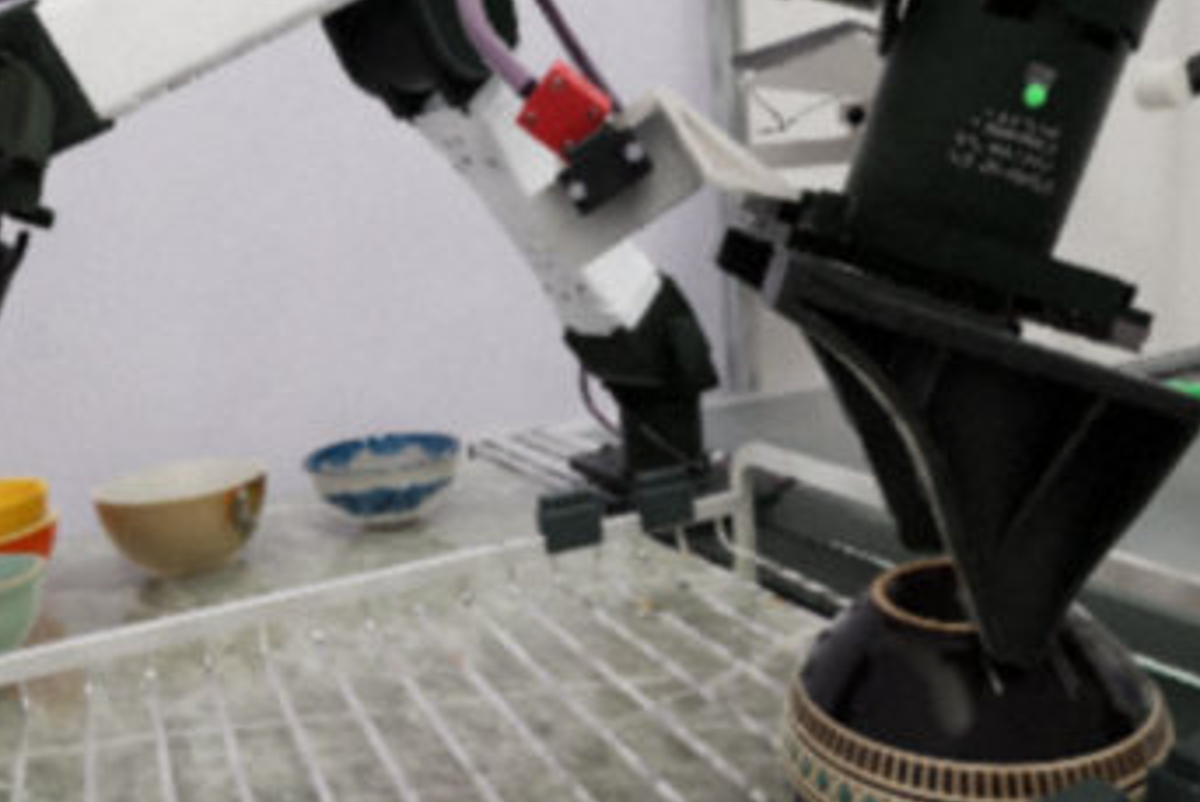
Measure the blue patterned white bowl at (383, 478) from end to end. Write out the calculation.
Actual span ~ 10.0 cm
Endpoints: (312, 483), (451, 483)
Span in pixels = 451 - 312 = 139 px
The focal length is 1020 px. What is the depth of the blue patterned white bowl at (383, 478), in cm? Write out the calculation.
Distance from the camera = focal length * actual span / span in pixels = 1020 * 10.0 / 139 = 73.4 cm
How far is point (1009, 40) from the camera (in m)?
0.240
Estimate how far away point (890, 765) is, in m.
0.269
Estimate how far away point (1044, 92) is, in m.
0.241
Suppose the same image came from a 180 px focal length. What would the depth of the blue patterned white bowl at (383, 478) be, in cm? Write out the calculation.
Distance from the camera = focal length * actual span / span in pixels = 180 * 10.0 / 139 = 12.9 cm
